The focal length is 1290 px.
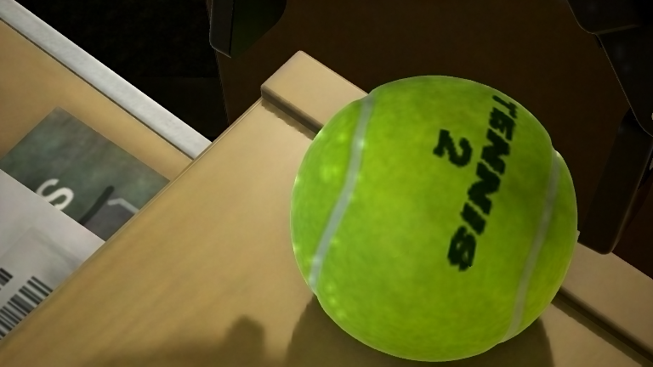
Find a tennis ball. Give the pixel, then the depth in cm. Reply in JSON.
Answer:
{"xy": [451, 221], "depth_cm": 26.9}

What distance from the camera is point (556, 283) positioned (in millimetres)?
288

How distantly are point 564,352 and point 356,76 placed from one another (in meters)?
0.279

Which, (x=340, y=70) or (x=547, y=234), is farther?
(x=340, y=70)

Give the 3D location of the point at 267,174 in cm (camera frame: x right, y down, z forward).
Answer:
(-1.6, -0.2, 35.1)

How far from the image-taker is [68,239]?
1.229 ft

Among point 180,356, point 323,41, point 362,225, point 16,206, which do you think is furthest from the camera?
point 323,41

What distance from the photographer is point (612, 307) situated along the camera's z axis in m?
0.320

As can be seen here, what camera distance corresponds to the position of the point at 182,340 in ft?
1.064

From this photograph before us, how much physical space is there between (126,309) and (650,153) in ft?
0.484

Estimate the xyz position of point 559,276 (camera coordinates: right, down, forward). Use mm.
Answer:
(52, 21, 288)

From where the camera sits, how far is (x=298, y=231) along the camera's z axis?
0.290 metres

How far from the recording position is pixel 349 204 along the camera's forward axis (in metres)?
0.276

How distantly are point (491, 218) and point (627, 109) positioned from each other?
0.636 ft

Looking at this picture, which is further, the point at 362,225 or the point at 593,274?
the point at 593,274

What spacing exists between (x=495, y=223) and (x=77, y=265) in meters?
0.147

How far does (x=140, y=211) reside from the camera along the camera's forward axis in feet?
1.134

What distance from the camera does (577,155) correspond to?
1.609 feet
